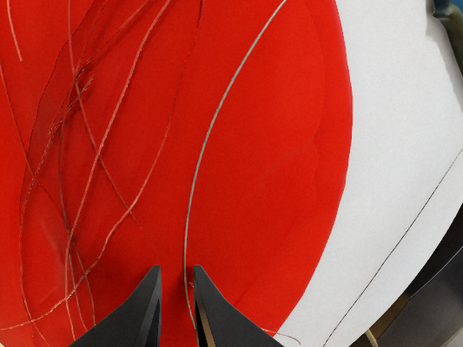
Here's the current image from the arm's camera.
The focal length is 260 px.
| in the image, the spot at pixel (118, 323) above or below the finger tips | below |
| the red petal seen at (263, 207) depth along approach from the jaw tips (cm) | 1.0 |
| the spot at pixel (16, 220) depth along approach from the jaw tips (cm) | 0.8 |
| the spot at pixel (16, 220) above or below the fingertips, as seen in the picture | above |
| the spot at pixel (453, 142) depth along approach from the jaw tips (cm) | 1.5 |
